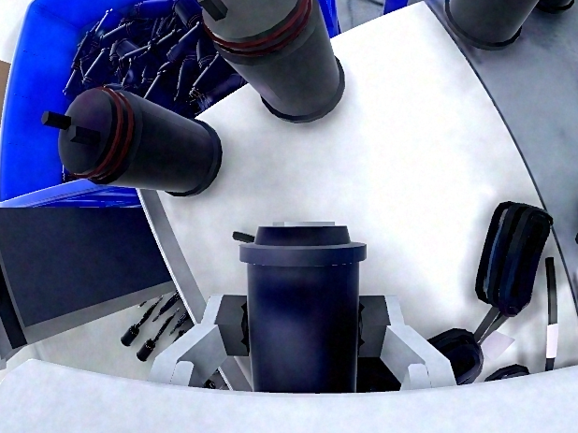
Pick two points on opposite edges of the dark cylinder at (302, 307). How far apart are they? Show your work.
True size ≈ 3.8 cm
Endpoints: (246, 307), (358, 307)
Apparent size = 358 - 246 = 112 px
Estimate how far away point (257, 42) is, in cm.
8.7
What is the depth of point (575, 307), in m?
0.156
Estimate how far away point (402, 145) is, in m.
0.164
